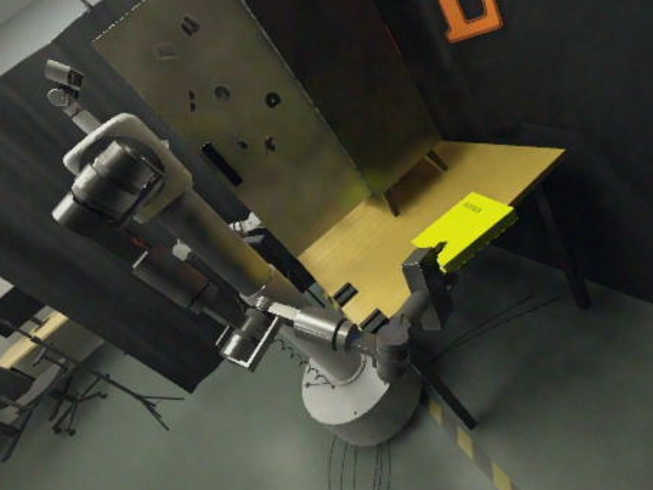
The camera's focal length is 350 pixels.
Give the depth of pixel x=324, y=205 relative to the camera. 118.4 centimetres.
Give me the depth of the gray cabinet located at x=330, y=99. 104.7 centimetres.
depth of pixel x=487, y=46 101.8 centimetres.
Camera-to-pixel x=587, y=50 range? 81.5 centimetres.
